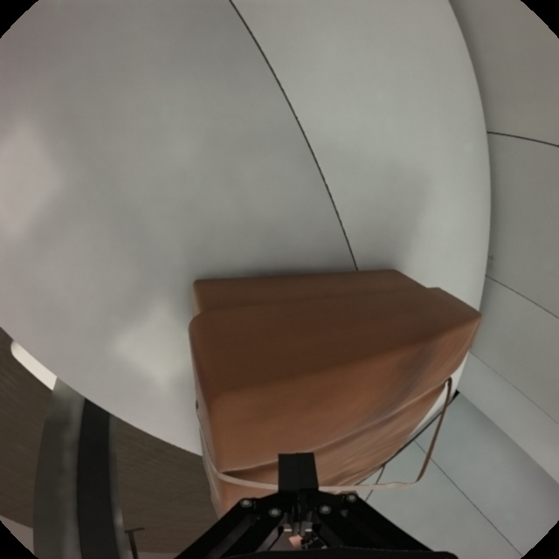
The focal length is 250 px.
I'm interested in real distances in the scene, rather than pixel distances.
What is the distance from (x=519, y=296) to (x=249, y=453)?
72.6 cm

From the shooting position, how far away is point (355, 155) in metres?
0.245

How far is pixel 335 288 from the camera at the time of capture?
9.90 inches

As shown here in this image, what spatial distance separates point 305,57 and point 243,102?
0.082 m

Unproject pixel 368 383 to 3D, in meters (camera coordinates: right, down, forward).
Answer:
(0.057, 0.067, 0.148)

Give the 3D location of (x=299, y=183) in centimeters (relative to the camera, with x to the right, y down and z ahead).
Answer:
(1.9, -9.3, 23.5)

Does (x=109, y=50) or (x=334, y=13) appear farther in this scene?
(x=334, y=13)

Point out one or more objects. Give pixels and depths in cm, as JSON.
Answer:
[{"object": "brown box", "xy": [360, 405], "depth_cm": 15.6}]

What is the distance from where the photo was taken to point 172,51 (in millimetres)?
135

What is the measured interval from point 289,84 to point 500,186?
49.9 cm

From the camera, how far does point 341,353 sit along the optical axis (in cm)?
13.9

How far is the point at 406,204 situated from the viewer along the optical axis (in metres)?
0.306

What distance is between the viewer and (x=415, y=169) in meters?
0.286

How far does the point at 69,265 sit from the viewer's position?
174mm

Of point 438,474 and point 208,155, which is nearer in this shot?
point 208,155

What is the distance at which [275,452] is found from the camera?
0.141m

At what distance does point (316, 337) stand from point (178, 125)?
0.192 metres

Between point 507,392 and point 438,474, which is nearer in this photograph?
point 507,392
